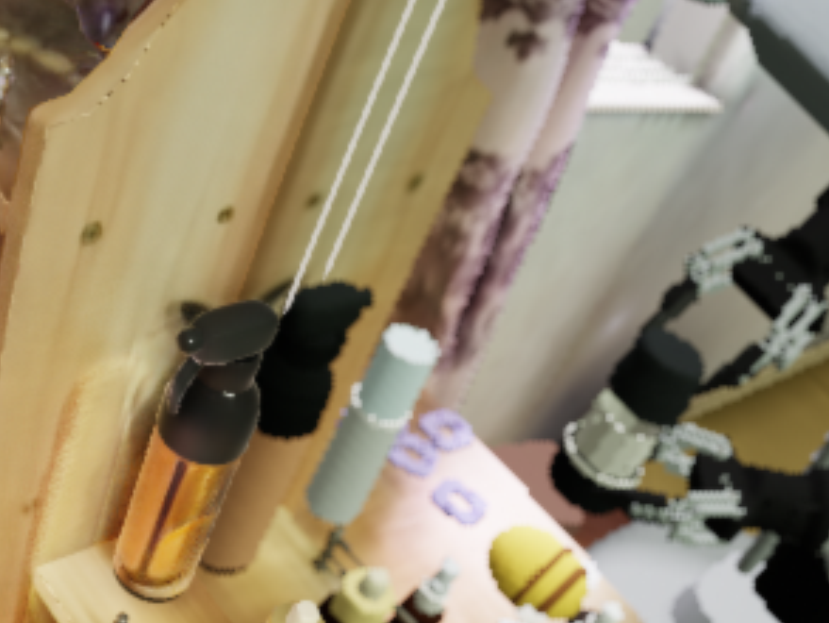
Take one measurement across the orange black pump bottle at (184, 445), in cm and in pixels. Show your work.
Actual size ≈ 4.8 cm
Endpoints: (151, 436), (240, 461)
Apparent size = √((240 - 151)² + (461 - 436)²) = 92 px
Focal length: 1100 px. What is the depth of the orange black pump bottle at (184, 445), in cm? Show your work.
Distance = focal length · actual size / apparent size = 1100 · 4.8 / 92 = 57.4 cm
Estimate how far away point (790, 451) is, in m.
0.358
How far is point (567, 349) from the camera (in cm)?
42.2
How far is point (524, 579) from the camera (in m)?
0.471
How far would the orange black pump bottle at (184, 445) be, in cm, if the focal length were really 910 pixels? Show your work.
Distance = focal length · actual size / apparent size = 910 · 4.8 / 92 = 47.5 cm
